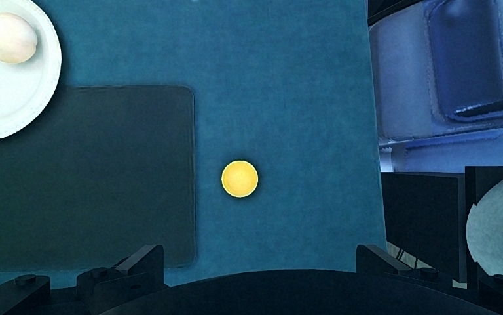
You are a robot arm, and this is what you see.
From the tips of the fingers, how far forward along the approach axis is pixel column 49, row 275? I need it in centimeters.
28.8cm.
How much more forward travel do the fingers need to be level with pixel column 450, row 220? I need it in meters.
0.301m.
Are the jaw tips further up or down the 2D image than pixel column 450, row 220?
Down.
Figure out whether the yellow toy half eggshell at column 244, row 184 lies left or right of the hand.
Left.
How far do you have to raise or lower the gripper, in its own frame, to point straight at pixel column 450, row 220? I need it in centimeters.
3.3cm down.
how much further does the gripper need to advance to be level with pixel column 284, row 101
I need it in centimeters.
28.5cm.
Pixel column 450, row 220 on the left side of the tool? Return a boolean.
False
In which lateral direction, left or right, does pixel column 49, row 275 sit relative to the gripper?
Left.
